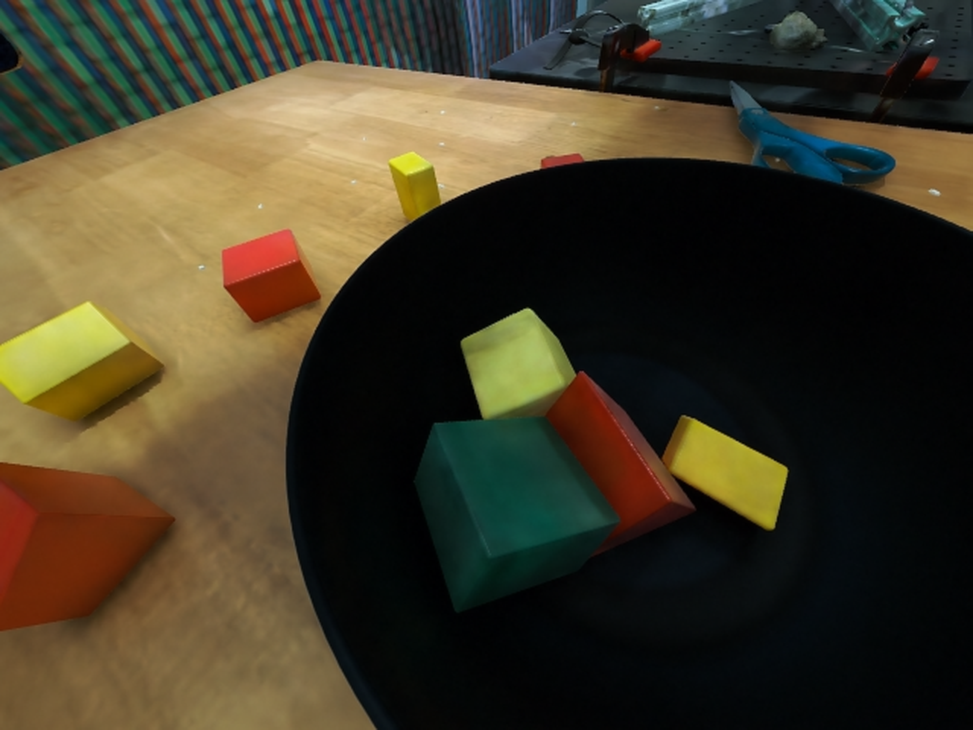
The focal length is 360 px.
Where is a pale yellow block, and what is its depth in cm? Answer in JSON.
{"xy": [531, 364], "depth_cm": 11.5}
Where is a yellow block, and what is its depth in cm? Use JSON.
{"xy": [84, 342], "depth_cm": 15.5}
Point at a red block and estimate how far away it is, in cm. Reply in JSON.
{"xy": [621, 446], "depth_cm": 9.1}
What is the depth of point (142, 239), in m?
0.269
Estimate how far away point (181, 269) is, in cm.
23.8
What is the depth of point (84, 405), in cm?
16.4
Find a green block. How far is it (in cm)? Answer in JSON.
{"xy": [540, 513], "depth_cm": 8.4}
